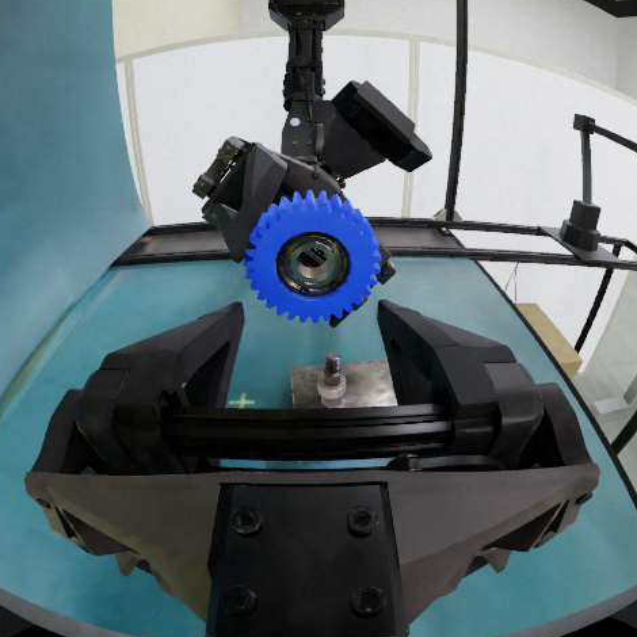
Q1. How far does the camera sit from pixel (330, 466)? Measure in centimetres.
A1. 28.7 centimeters

Q2. Pixel (302, 281) is how far from the camera? Measure in centimetres.
A2. 16.9 centimeters

Q3. Give me the range from the camera to pixel (282, 212). Measure in centimetres.
A3. 14.5 centimeters

Q4. Pixel (10, 334) is less than 70 centimeters from camera, true? Return a boolean.
A4. true

Q5. Between pixel (347, 377) and pixel (442, 277), which is nearer the lens?
A5. pixel (347, 377)

Q6. For this image, determine the depth of pixel (227, 271). Measure in centimetres.
A6. 59.4 centimeters

Q7. Please determine how far apart pixel (302, 281) and pixel (330, 466) are. Measure in centimetres.
A7. 18.9 centimeters

